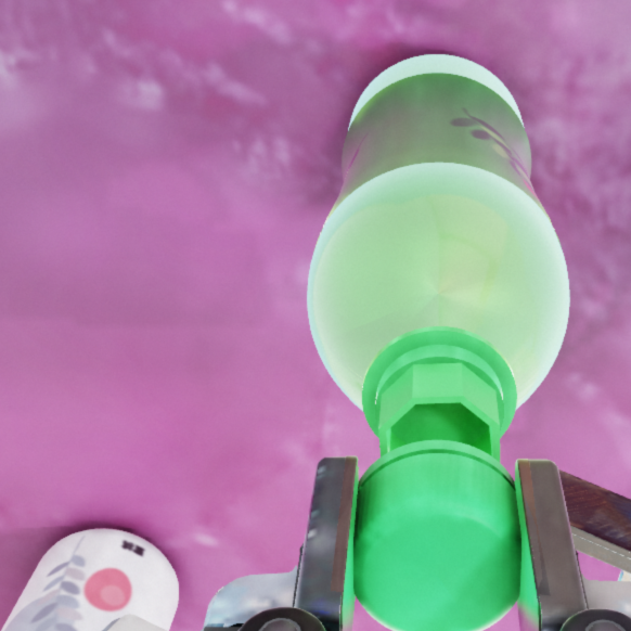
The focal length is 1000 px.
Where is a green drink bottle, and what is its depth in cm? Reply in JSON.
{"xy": [411, 325], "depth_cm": 20.7}
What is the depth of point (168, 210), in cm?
38.7
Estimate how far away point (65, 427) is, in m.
0.430
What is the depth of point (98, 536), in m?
0.441
